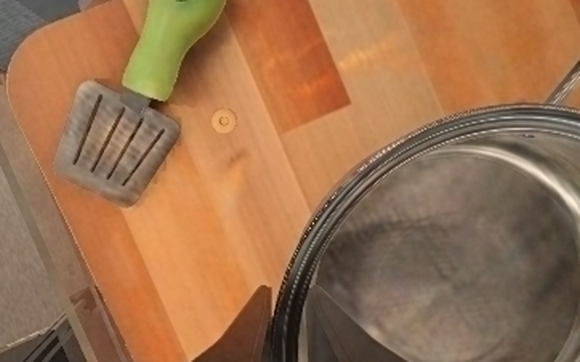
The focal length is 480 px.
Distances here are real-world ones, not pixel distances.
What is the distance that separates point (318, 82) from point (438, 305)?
8.2cm

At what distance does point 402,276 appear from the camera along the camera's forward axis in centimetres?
12.8

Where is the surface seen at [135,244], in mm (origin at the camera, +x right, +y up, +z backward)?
(-54, -21, -167)

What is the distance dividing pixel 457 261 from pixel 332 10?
94 millimetres

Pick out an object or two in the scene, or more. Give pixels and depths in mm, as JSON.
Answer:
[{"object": "spatula", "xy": [173, 26], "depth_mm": 141}]

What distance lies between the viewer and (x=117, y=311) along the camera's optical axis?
16.9 centimetres

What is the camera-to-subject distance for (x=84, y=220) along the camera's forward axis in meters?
0.17

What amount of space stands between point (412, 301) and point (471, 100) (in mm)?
83

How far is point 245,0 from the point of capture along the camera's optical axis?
163 mm

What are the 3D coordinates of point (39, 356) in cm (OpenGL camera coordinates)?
(-24.1, -16.7, -47.0)

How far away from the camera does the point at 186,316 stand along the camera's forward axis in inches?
6.74

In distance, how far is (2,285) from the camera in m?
0.67

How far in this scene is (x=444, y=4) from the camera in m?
0.17

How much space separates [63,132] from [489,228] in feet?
0.44

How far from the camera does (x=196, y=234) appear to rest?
0.554 feet
